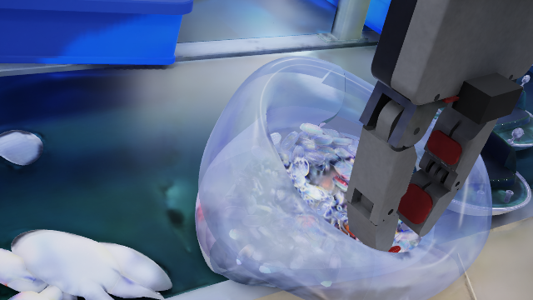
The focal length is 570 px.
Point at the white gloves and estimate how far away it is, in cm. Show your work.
Location: (111, 268)
Edges: (23, 258), (172, 285)
Span in pixels = √((172 − 23)² + (285 − 258)²) = 151 px
Real span ≈ 11.7 cm
Depth = focal length × real span / span in pixels = 570 × 11.7 / 151 = 44.2 cm
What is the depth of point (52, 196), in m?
0.542
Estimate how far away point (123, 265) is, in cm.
46.7
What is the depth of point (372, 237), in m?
0.461
